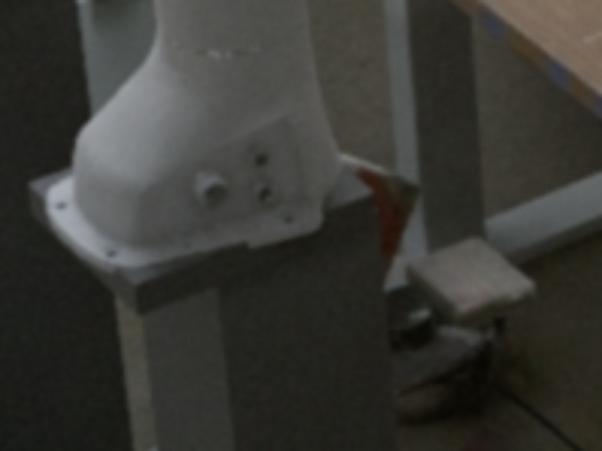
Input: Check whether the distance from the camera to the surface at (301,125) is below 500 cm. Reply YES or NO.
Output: YES
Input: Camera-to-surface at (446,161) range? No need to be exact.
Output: 457 cm
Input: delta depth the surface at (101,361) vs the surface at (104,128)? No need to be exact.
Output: 65 cm
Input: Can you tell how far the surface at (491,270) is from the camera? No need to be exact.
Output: 318 cm
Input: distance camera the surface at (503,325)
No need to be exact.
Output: 447 cm
